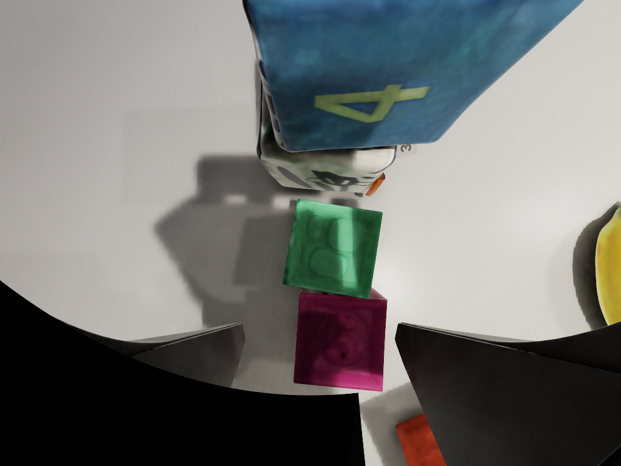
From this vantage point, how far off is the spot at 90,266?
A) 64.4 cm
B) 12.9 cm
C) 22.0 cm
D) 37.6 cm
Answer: C) 22.0 cm
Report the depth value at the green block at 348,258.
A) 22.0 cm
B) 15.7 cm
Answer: B) 15.7 cm
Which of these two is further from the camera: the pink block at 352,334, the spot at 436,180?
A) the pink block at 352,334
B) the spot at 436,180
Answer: B) the spot at 436,180
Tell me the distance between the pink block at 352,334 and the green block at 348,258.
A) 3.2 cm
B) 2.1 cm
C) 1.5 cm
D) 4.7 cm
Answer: D) 4.7 cm
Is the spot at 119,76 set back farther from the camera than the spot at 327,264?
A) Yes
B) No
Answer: A) Yes
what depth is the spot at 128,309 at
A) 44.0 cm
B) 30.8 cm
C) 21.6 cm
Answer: C) 21.6 cm
